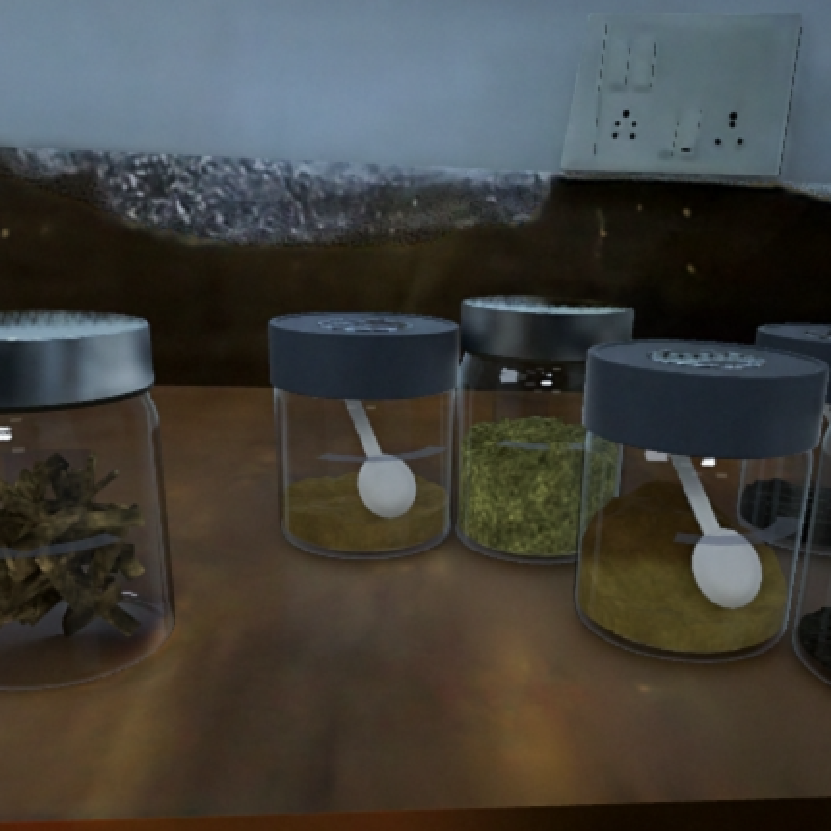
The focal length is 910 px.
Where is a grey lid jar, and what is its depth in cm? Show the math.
Position in the image: (679, 554)
Opposite edges: (576, 541), (797, 560)
Size in pixels = √((797 - 576)² + (560 - 541)²) = 222 px
Physical size ≈ 8.3 cm
Distance = focal length · physical size / size in pixels = 910 · 8.3 / 222 = 34.0 cm
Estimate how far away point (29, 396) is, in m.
0.271
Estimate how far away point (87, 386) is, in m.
0.281
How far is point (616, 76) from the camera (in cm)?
88.9
